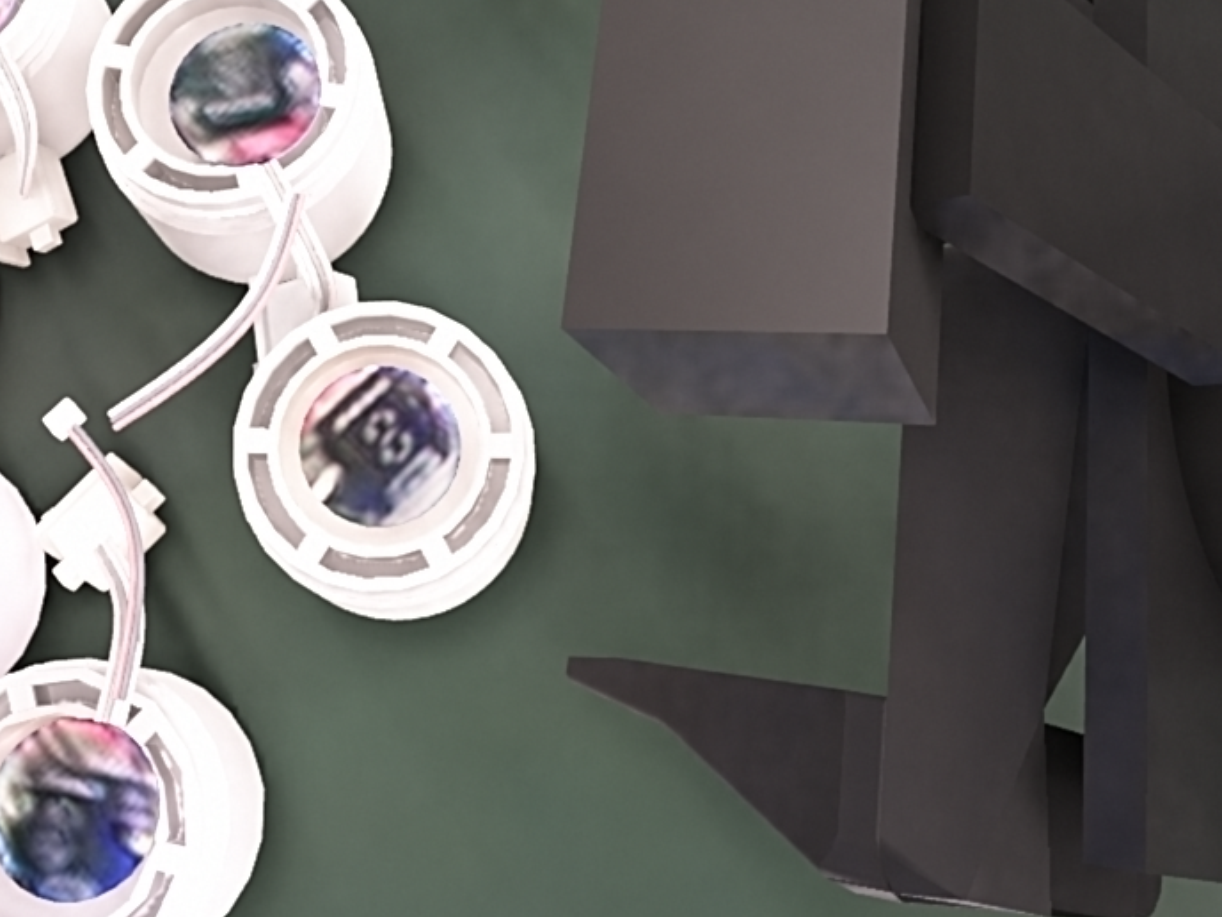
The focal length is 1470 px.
The span of the white cylinder housing at (427, 441) from edge to edge is 5 centimetres.
The white cylinder housing at (427, 441) is at a depth of 26 centimetres.
